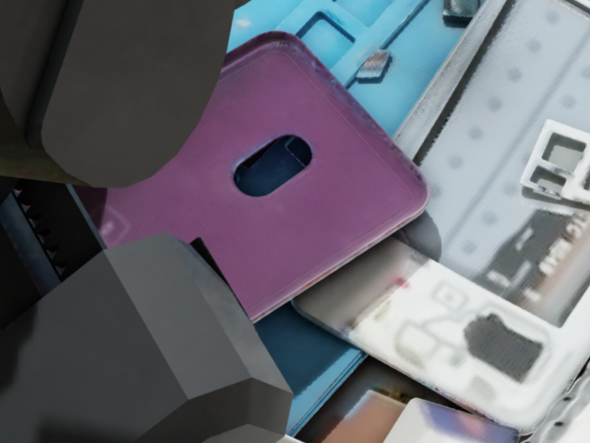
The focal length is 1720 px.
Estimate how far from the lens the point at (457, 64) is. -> 46.8 cm
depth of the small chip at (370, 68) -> 48.3 cm
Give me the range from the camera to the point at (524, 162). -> 46.3 cm
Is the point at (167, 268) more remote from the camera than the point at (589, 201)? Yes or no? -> no
